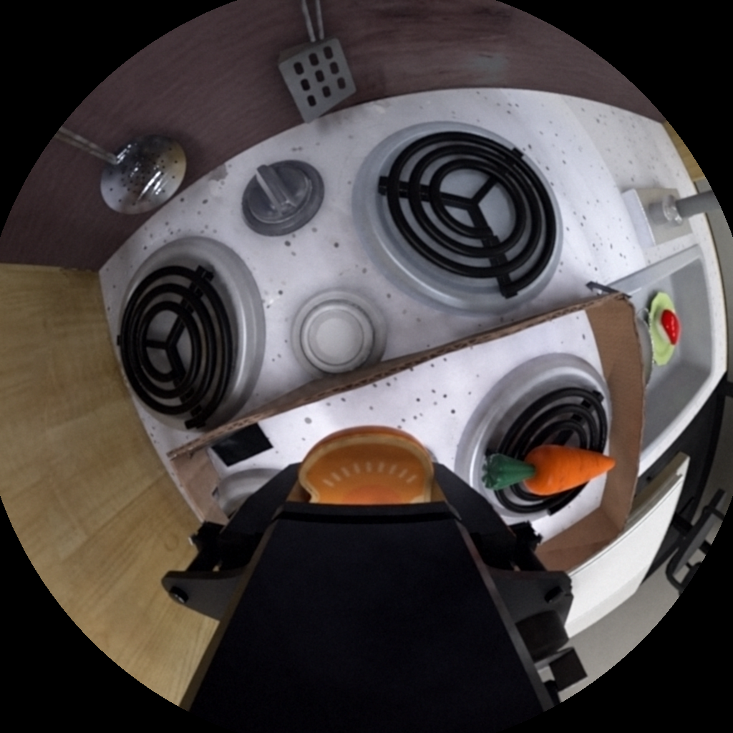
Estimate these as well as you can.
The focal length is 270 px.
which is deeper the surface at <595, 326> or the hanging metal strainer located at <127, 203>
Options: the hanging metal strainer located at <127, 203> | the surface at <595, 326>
the surface at <595, 326>
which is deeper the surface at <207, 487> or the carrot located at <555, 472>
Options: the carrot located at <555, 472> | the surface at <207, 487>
the surface at <207, 487>
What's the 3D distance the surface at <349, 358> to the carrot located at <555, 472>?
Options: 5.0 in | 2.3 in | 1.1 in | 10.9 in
5.0 in
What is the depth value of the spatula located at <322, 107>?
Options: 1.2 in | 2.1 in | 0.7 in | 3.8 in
3.8 in
